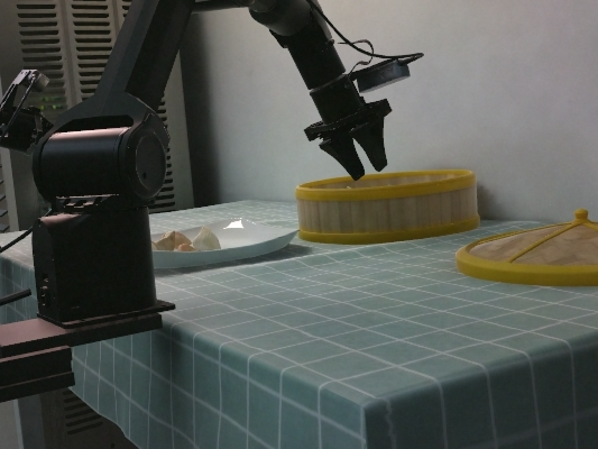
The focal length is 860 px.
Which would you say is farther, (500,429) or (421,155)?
(421,155)

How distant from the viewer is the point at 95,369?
91.4 cm

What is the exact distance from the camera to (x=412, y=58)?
3.752ft

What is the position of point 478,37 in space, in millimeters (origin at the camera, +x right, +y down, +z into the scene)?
(255, -265, 1215)

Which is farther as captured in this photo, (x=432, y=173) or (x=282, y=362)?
(x=432, y=173)

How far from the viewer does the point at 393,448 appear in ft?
1.669

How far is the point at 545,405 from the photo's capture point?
0.574m

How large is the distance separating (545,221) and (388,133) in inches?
14.01

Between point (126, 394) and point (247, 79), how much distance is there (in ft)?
3.548

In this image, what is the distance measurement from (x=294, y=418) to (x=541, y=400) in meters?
0.165

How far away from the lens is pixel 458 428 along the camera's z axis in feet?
1.754

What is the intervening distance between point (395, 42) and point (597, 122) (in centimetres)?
41.5

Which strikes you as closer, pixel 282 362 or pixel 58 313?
pixel 282 362

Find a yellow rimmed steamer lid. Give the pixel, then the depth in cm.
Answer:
(579,252), 80.2 cm

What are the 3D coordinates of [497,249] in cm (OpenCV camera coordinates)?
(20.0, 2.5, 86.3)

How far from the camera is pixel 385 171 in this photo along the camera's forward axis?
1.441 m

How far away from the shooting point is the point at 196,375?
69.7 cm

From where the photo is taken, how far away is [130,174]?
675 millimetres
